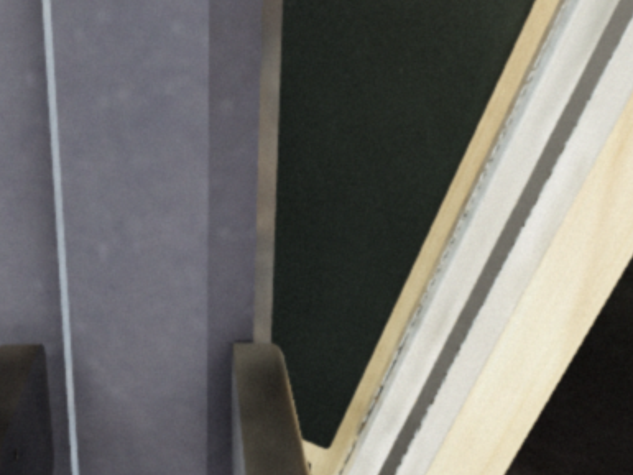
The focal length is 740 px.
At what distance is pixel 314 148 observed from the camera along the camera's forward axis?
0.389 metres

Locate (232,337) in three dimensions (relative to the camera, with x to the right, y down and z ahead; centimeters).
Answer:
(-1.1, 1.3, 9.7)

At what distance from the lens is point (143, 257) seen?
91mm

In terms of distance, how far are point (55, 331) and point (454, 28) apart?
0.964ft

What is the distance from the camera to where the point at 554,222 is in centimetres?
37.0

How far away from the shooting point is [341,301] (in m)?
0.423

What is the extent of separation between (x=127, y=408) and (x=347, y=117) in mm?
296

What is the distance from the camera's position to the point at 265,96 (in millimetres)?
91

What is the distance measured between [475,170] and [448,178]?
2.3 cm

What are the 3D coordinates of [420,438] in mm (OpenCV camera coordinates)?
(54, 107, 427)

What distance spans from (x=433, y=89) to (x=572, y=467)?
111.2 cm

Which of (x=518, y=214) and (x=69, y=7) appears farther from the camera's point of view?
(x=518, y=214)

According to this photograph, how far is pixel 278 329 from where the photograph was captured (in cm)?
43.5

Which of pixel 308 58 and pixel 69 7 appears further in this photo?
pixel 308 58

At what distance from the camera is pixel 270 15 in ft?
0.291

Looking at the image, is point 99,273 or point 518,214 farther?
point 518,214

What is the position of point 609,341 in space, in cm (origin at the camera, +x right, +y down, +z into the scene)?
(43.6, 15.2, 123.5)

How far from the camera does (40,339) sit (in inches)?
4.25

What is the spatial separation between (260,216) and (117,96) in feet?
0.080

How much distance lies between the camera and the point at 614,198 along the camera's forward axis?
1.314 ft

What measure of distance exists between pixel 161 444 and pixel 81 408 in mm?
12
